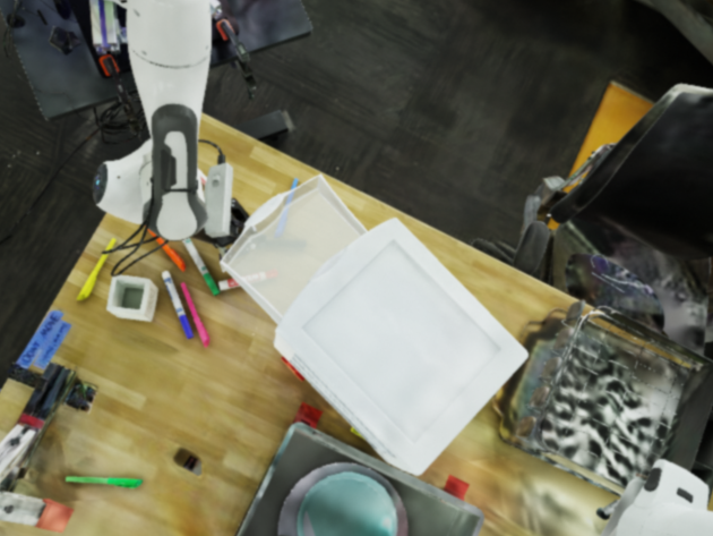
Given the point at (531, 113) and the light teal dish at (328, 509), the farther one from the lens is the point at (531, 113).
Checking the point at (102, 188) against the white square pen holder at (130, 295), the farther from the camera turns out to be the white square pen holder at (130, 295).
The vector from the white square pen holder at (130, 295) to the light teal dish at (328, 509) has a length of 0.56 metres.
The actual distance between the dish rack at (526, 431) and the point at (531, 113) is close to 1.45 metres.
From the viewpoint of this photo, the dish rack at (526, 431) is 1.24 metres away.
